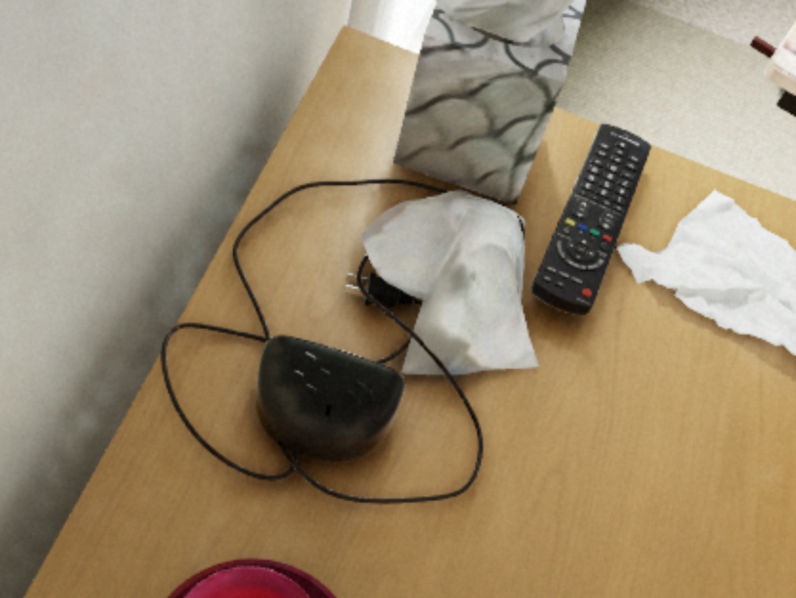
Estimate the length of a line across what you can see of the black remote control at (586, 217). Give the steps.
Real size ≈ 4.9 cm
Endpoints: (564, 208), (620, 231)
Apparent size = √((620 − 564)² + (231 − 208)²) = 61 px
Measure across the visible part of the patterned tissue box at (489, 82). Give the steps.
Real size ≈ 10.9 cm
Endpoints: (416, 63), (557, 101)
Apparent size = √((557 − 416)² + (101 − 63)²) = 146 px
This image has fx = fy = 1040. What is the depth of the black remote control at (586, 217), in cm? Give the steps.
Distance = focal length × real size / apparent size = 1040 × 4.9 / 61 = 83.5 cm
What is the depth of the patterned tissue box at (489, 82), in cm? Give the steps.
Distance = focal length × real size / apparent size = 1040 × 10.9 / 146 = 77.6 cm
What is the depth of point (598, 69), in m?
2.178
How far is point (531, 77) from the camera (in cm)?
76.1
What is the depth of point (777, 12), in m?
2.408
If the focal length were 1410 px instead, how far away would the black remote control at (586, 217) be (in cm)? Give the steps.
Distance = focal length × real size / apparent size = 1410 × 4.9 / 61 = 113.3 cm
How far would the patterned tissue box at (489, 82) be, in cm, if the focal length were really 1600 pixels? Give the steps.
Distance = focal length × real size / apparent size = 1600 × 10.9 / 146 = 119.5 cm
